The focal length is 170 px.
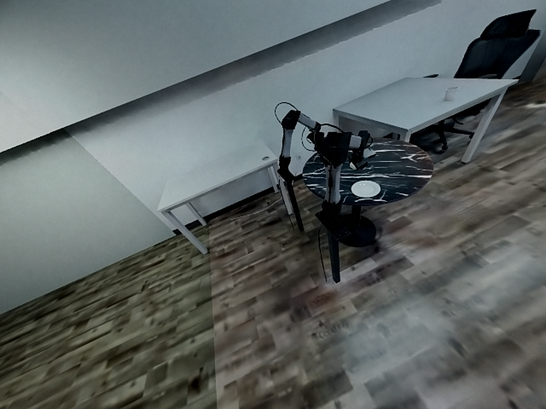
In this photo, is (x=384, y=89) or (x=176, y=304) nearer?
(x=176, y=304)

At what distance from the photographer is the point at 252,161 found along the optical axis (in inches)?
65.79

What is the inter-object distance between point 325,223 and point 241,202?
1.680 meters

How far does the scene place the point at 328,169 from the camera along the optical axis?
0.743m

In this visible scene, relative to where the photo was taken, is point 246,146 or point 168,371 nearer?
point 168,371

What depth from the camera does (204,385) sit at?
1.166 metres

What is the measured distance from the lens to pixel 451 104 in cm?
139.0

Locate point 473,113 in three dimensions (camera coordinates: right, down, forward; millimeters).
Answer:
(2200, -995, 1886)

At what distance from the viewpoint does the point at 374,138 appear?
1427 millimetres

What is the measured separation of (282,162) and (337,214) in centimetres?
63.7

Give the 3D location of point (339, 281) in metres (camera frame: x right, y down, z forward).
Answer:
(0.536, 0.626, 1.396)

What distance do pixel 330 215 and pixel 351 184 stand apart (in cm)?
37.8

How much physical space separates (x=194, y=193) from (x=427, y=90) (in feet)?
8.007

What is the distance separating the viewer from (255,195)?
96.11 inches

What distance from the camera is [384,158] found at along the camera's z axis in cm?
120.4

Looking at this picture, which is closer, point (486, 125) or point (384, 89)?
point (486, 125)

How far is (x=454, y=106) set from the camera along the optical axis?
1353 millimetres
